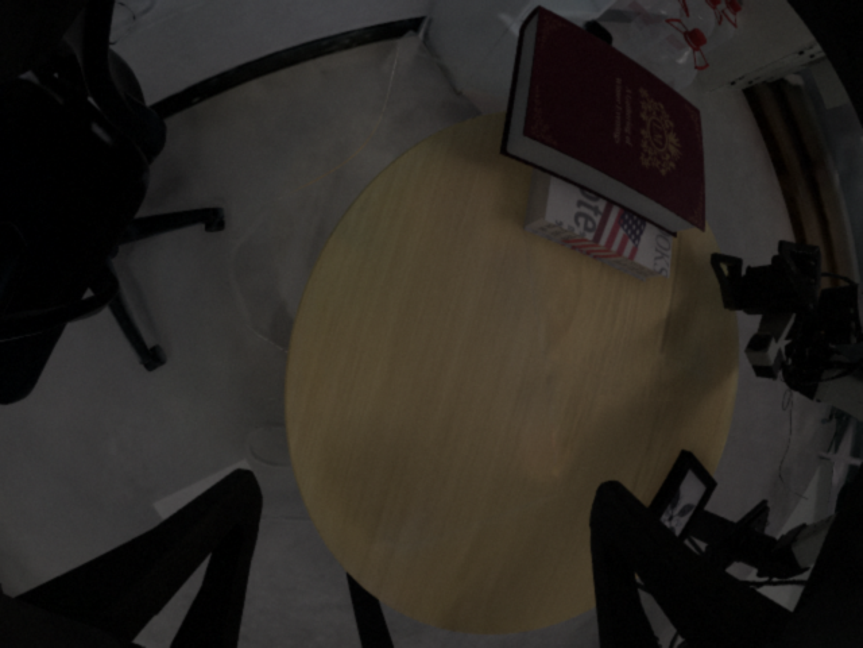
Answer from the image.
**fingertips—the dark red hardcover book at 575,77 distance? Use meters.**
Approximately 0.340 meters.

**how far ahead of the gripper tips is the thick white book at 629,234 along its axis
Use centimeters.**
The thick white book at 629,234 is 28.8 centimeters ahead.

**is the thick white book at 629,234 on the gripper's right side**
yes

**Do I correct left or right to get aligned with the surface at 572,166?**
The answer is right.

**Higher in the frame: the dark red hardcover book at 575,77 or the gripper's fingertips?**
The dark red hardcover book at 575,77 is higher in the frame.

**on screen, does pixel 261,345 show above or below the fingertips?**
In the picture, pixel 261,345 is above the fingertips.

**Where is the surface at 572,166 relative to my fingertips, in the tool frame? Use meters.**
It's 0.112 meters right, 0.057 meters up and 0.265 meters forward.

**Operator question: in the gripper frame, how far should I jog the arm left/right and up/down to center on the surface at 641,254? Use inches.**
The in-plane displacement from the gripper axis to the surface at 641,254 amounts to 7.9 inches right and 0.9 inches down.

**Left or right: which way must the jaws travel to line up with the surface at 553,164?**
Right, as far as I can tell.

